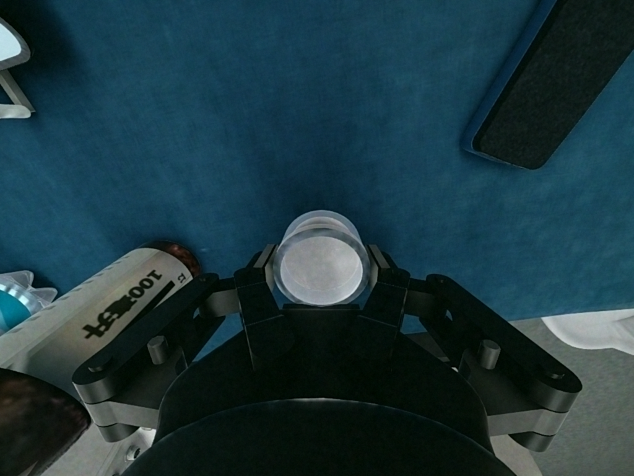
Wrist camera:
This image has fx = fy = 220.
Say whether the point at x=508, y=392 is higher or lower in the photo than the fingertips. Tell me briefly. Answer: In the photo, the point at x=508, y=392 appears lower than the fingertips.
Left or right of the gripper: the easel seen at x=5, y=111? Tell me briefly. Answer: Looks like left.
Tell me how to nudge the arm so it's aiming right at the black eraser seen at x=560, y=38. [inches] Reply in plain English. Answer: 5.2 inches right and 5.1 inches up in the end effector's frame.
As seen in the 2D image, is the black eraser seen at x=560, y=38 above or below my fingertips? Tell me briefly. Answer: In the 2D image, the black eraser seen at x=560, y=38 is above the fingertips.
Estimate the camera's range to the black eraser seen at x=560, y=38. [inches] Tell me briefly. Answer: Around 4.9 inches.
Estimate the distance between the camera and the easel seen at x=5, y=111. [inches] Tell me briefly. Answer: It's roughly 5.8 inches from the lens.
